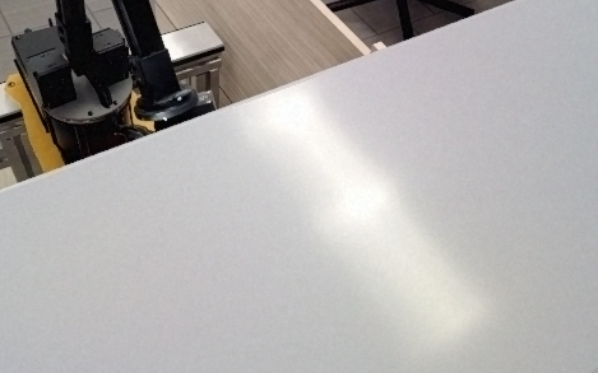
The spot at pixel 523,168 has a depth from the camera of 8.6 inches.
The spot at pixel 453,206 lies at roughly 8.1 inches from the camera.
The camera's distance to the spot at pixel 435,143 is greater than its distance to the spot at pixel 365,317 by 1.8 inches.
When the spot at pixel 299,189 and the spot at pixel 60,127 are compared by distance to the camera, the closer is the spot at pixel 299,189.
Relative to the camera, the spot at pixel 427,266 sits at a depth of 7.5 inches.
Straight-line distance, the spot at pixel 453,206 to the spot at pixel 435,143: 1.1 inches.
